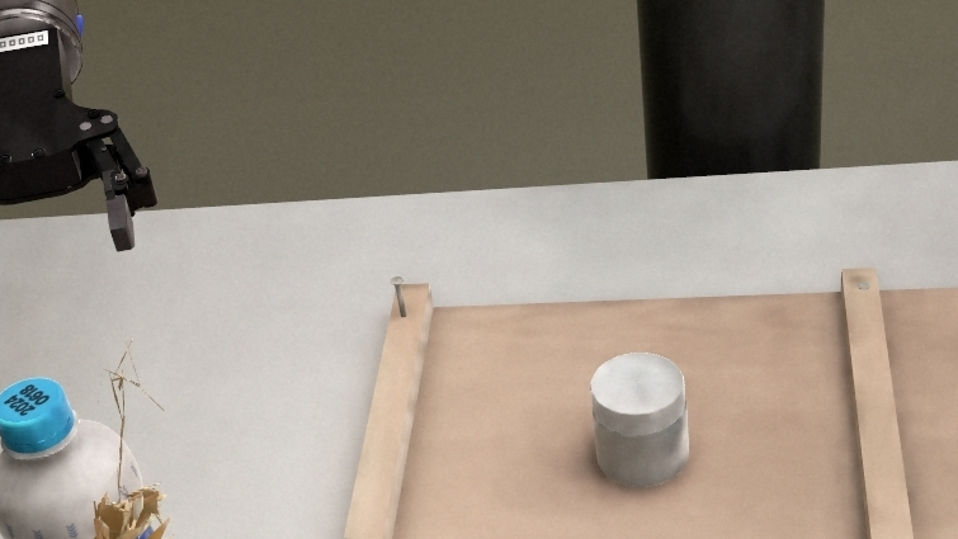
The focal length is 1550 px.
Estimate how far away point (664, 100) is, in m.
1.090
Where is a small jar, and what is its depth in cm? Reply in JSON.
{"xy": [628, 469], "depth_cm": 83.1}
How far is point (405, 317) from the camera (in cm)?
94.3
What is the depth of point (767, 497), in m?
0.821
